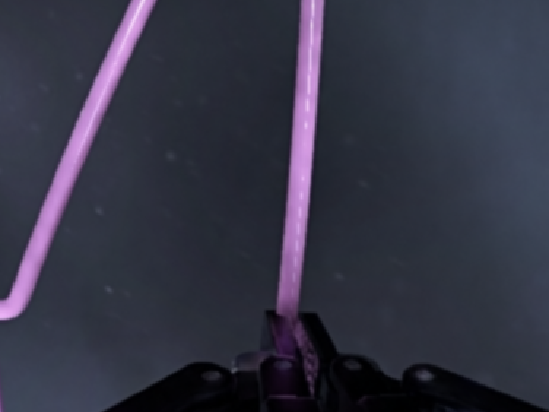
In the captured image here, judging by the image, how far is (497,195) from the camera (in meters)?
0.305

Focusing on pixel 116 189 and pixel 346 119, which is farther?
pixel 116 189

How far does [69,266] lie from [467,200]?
298mm

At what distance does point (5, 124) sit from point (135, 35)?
29.3 cm

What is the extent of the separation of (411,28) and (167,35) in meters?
0.162

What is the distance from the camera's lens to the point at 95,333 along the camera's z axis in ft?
1.263

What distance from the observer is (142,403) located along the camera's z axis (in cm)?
10.1

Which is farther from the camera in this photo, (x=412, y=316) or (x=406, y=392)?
(x=412, y=316)

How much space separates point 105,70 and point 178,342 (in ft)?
0.884

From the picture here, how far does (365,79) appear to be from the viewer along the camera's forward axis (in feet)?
1.023

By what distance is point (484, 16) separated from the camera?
0.949 feet

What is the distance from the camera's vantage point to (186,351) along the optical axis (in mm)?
369

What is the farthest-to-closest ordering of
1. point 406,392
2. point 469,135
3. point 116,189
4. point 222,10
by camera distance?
1. point 116,189
2. point 222,10
3. point 469,135
4. point 406,392

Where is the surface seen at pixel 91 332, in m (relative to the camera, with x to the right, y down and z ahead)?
(-0.147, 0.102, 0.386)

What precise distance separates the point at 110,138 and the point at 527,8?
299 millimetres

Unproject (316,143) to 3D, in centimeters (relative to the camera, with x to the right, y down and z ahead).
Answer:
(2.7, -3.9, 32.5)

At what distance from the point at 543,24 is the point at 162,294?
32.2 cm

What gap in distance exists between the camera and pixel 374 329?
0.335 meters

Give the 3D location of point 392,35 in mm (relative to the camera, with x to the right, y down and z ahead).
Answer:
(75, -106, 304)

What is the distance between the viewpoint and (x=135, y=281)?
369 mm

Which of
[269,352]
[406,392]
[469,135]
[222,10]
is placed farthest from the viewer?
[222,10]

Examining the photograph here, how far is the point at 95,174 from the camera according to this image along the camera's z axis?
36.2 cm
